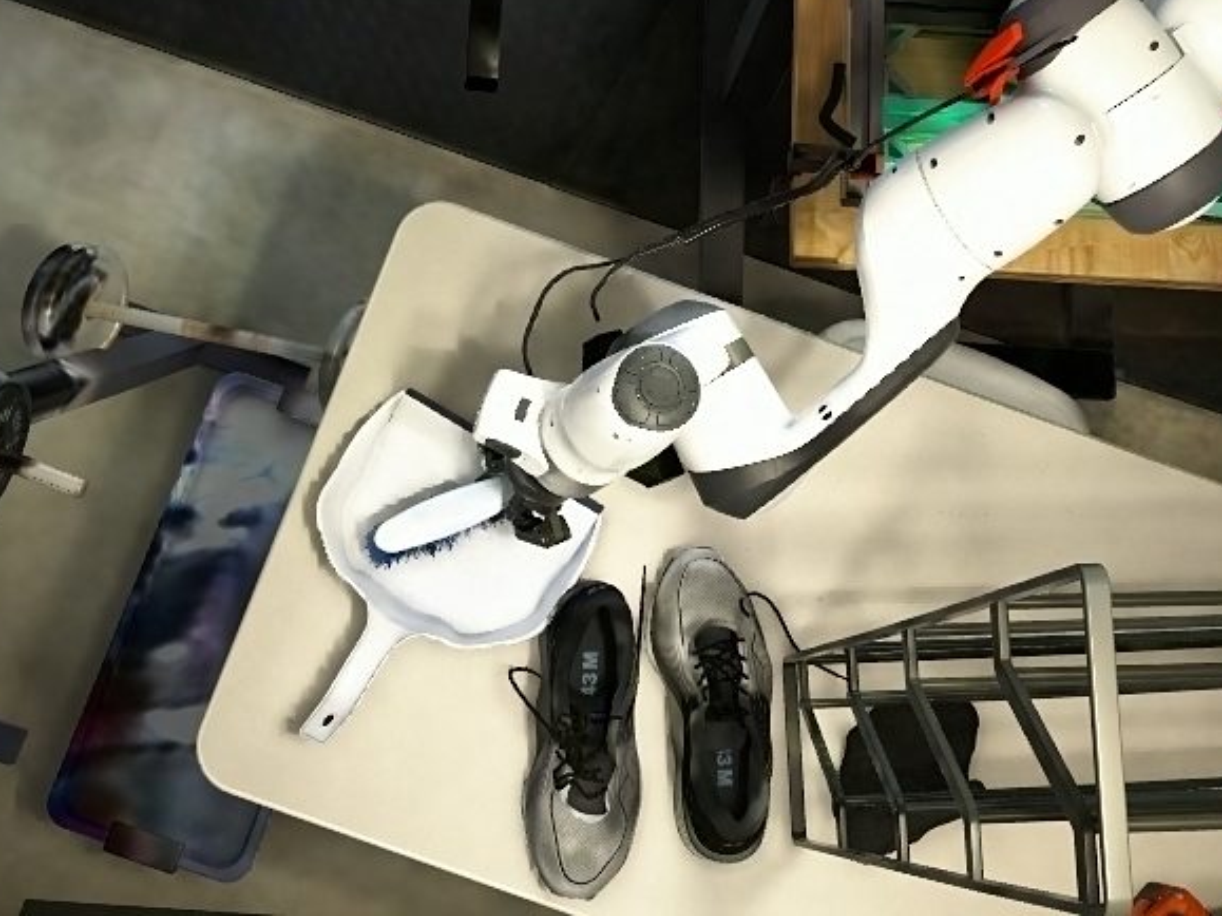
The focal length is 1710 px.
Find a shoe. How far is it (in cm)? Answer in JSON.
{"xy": [587, 815], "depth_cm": 154.6}
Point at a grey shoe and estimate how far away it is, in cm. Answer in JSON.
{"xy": [705, 682], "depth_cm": 155.8}
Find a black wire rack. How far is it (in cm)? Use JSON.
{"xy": [1111, 794], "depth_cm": 84.1}
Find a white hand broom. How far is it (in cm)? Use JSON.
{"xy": [383, 547], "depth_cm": 156.2}
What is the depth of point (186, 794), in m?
2.215
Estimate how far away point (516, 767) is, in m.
1.610
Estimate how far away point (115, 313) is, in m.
2.142
